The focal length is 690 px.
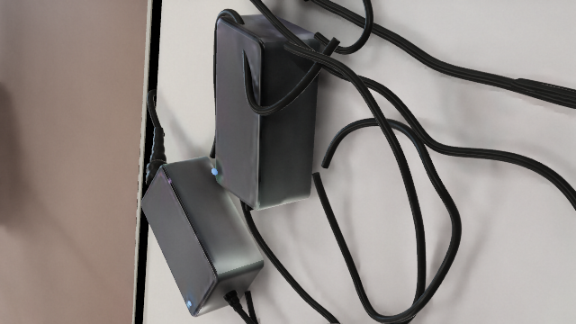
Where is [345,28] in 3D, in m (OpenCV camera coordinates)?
(0.026, -0.060, 0.309)

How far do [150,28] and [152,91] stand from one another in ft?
0.135

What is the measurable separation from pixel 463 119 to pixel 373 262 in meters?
0.089

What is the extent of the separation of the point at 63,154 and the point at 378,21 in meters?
0.382

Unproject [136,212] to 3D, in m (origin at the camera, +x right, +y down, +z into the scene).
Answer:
(-0.111, 0.037, 0.502)

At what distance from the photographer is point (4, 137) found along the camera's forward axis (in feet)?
2.341

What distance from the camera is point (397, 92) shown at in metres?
0.292

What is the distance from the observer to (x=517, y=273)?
0.858ft

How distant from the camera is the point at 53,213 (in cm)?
63.9

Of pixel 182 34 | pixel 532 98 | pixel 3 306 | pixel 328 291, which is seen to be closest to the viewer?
pixel 532 98

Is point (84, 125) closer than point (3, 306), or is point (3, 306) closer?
point (84, 125)

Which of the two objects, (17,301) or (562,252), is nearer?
(562,252)

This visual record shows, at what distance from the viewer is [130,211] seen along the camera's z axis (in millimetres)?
510

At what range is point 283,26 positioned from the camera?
309 millimetres

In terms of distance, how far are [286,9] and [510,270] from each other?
162 mm

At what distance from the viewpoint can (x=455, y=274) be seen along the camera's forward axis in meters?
0.285

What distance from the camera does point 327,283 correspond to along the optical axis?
13.86 inches
